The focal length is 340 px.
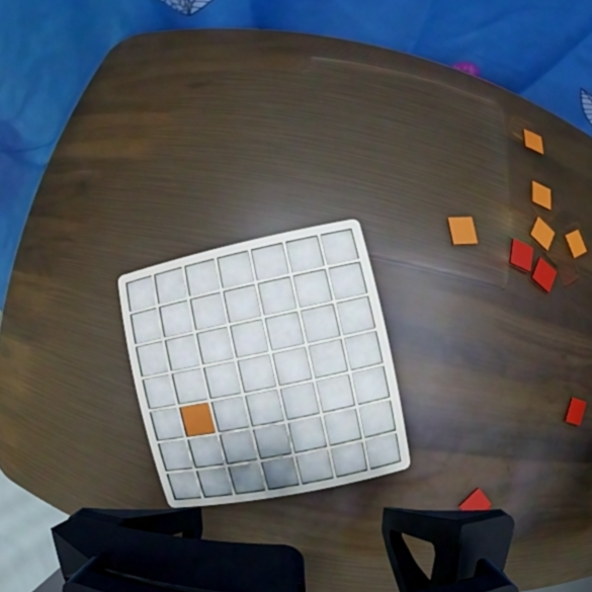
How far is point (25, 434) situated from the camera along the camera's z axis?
268 millimetres

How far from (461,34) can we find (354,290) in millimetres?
358

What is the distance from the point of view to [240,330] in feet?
0.89

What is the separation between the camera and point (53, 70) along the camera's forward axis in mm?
257

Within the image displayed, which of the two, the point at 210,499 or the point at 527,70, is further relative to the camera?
the point at 527,70

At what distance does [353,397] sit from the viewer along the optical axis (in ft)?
0.85

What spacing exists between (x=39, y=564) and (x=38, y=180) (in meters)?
0.56

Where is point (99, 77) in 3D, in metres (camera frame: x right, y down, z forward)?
(-0.251, -0.290, 0.325)

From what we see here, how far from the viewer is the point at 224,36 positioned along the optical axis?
12.75 inches

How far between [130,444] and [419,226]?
0.33 m

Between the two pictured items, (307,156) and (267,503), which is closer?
(267,503)

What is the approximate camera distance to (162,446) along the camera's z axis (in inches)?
10.24

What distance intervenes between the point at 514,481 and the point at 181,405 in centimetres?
32.7

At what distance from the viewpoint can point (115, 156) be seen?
0.999 feet

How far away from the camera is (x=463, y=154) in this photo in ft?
0.96

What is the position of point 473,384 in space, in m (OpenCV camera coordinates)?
(0.158, 0.075, 0.264)
